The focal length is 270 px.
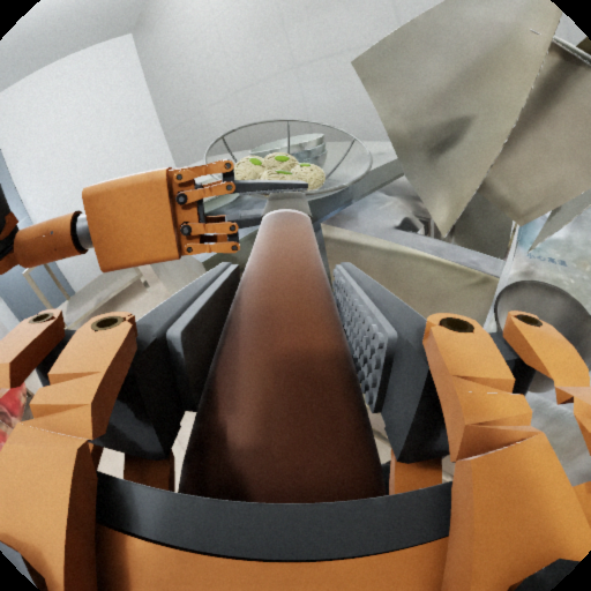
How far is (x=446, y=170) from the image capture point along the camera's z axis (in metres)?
0.252

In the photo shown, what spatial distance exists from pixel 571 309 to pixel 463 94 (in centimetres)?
29.8

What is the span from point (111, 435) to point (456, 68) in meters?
0.348

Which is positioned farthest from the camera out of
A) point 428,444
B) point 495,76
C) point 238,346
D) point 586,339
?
point 586,339

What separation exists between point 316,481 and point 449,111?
12.96 inches

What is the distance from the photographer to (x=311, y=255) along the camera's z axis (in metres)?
0.115

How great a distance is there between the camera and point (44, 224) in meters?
0.171

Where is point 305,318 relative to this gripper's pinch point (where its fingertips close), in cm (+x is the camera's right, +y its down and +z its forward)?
(0.7, 0.9, -3.6)

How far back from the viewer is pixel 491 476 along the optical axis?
0.012 meters

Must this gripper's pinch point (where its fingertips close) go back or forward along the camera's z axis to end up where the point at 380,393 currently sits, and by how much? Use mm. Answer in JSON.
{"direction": "back", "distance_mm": 58}

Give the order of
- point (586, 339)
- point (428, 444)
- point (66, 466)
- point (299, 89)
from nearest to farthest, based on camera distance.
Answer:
point (66, 466)
point (428, 444)
point (586, 339)
point (299, 89)

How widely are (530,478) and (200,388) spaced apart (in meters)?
0.060

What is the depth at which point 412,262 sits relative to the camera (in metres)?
0.289

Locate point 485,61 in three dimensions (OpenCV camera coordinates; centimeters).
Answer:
(18.0, -22.1, 13.8)

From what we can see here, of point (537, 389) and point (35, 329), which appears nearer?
point (35, 329)

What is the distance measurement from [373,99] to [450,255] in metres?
0.221

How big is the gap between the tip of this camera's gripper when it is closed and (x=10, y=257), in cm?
29.5

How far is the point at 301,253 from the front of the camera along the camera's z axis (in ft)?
0.375

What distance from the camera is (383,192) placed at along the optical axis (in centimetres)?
42.2

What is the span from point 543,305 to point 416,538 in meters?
0.415

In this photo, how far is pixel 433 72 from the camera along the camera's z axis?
19.0 cm

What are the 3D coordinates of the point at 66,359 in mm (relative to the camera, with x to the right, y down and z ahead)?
(-29, 8, 25)

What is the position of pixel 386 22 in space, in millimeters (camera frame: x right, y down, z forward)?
(337, -1014, 586)

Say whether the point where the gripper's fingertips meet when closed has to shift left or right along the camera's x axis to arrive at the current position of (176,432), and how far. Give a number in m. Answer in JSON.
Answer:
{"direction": "left", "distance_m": 0.021}

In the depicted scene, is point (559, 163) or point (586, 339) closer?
point (559, 163)

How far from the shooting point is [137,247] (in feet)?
0.681

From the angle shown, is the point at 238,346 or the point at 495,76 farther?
the point at 495,76
